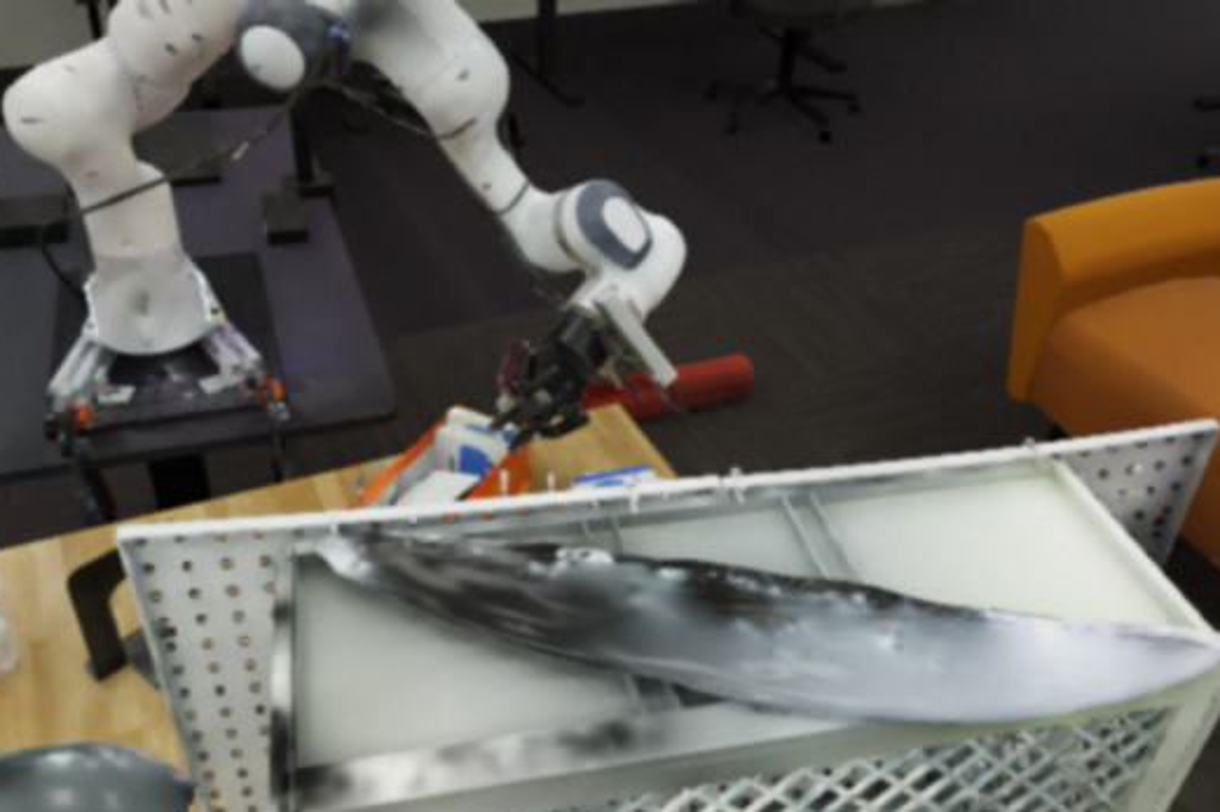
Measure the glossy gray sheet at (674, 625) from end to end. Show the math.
Real size ≈ 47.8 cm
Endpoints: (356, 581), (1156, 692)
Size in pixels = √((1156 − 356)² + (692 − 581)²) = 808 px
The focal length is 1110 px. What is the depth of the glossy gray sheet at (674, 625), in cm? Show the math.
Distance = focal length × real size ÷ size in pixels = 1110 × 47.8 ÷ 808 = 65.7 cm
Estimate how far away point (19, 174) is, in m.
2.088
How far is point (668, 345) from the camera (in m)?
3.089
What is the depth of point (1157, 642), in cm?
66.4
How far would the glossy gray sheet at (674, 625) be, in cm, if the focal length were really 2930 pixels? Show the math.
Distance = focal length × real size ÷ size in pixels = 2930 × 47.8 ÷ 808 = 173.3 cm
